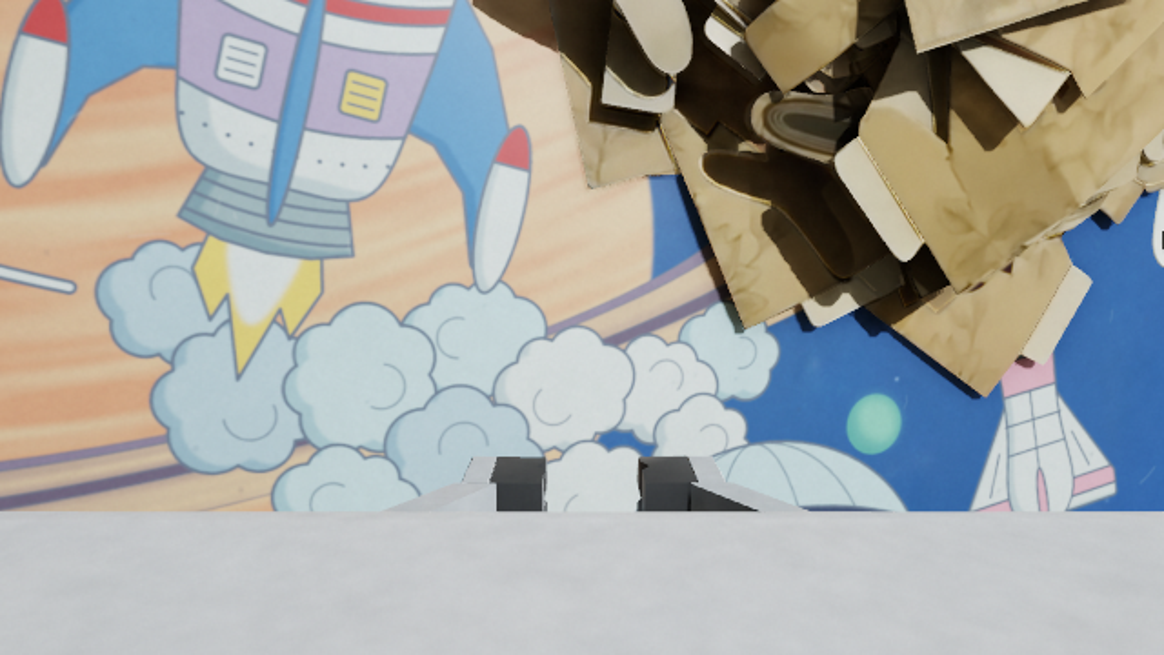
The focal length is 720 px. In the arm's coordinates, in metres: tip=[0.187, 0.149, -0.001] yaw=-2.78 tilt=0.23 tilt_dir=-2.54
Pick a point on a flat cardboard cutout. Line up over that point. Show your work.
Flat cardboard cutout: pixel (652, 17)
Where the gripper would land: (532, 409)
Gap right in the image: about 0.031 m
Gap up in the image: about 0.110 m
Image right, in the arm's axes = (cos(yaw), sin(yaw)) = (cos(-2.78), sin(-2.78)) = (-0.935, -0.354)
Image up, in the arm's axes = (-sin(yaw), cos(yaw)) = (0.354, -0.935)
Move = gap right * image right + gap up * image up = 0.031 * (-0.935, -0.354) + 0.110 * (0.354, -0.935) = (0.010, -0.114) m
New position = tip + move = (0.187, 0.149) + (0.010, -0.114) = (0.197, 0.035) m
Distance to move = sqrt(0.010^2 + (-0.114)^2) = 0.114 m
Lined up to begin with (within 0.02 m)? 0.114 >= 0.02, so no
